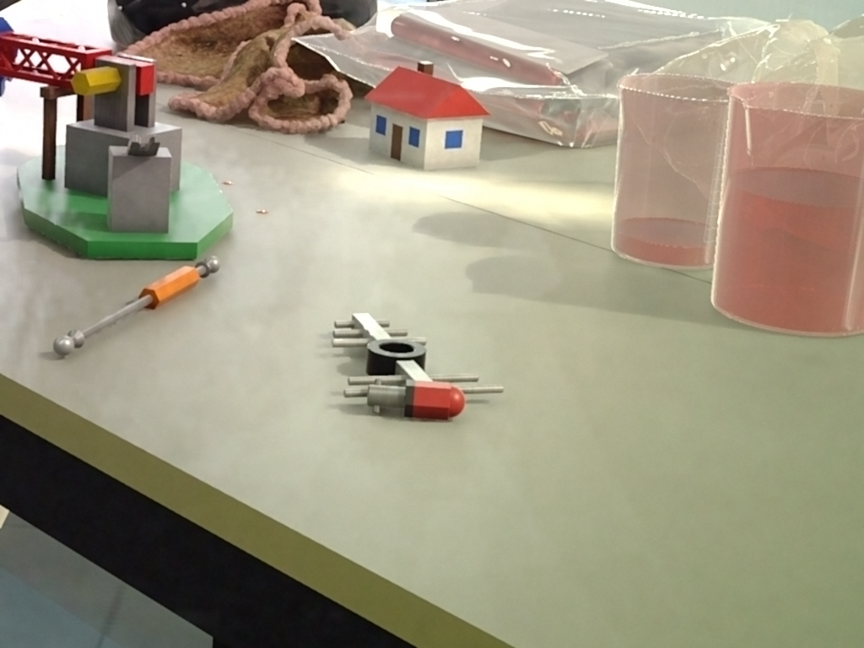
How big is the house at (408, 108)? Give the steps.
Physical size ≈ 8.2 cm
Edge pixels: (367, 93), (480, 136)
Size in pixels = √((480 - 367)² + (136 - 93)²) = 121 px
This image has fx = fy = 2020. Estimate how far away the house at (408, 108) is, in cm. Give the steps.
Distance = focal length × physical size / size in pixels = 2020 × 8.2 / 121 = 136.9 cm
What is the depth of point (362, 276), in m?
1.039
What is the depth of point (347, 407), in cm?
84.2
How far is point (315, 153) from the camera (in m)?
1.319
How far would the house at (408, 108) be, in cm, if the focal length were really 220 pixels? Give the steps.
Distance = focal length × physical size / size in pixels = 220 × 8.2 / 121 = 14.9 cm
